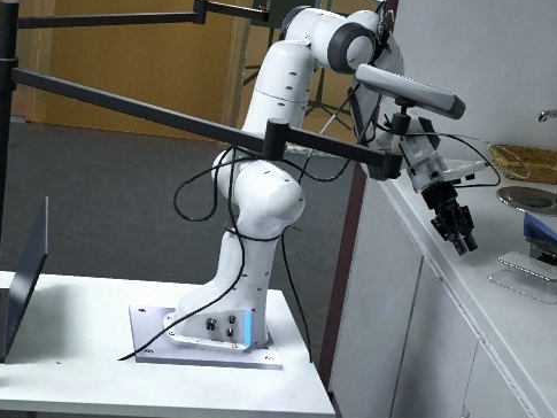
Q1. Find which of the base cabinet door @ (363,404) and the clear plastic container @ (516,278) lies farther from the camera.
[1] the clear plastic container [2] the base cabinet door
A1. 2

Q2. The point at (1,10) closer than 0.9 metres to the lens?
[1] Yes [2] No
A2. 2

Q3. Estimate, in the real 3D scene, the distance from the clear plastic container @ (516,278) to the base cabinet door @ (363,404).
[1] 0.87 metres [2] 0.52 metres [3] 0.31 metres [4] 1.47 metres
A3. 1

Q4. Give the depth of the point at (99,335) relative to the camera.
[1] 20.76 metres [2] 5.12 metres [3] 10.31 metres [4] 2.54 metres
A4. 4

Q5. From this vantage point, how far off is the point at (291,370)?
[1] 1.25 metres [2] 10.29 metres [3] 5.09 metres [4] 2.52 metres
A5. 4

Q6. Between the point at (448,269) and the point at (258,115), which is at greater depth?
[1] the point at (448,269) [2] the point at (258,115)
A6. 1

